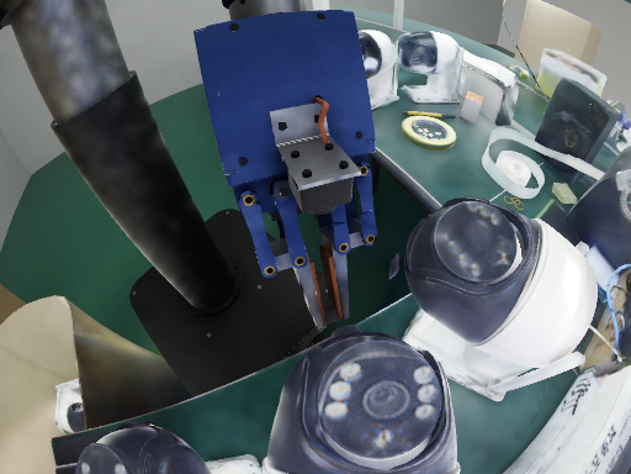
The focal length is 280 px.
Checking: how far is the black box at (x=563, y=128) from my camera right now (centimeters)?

~40 cm

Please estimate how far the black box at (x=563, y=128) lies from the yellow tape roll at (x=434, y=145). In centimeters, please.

~32 cm

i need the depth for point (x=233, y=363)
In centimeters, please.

~63 cm

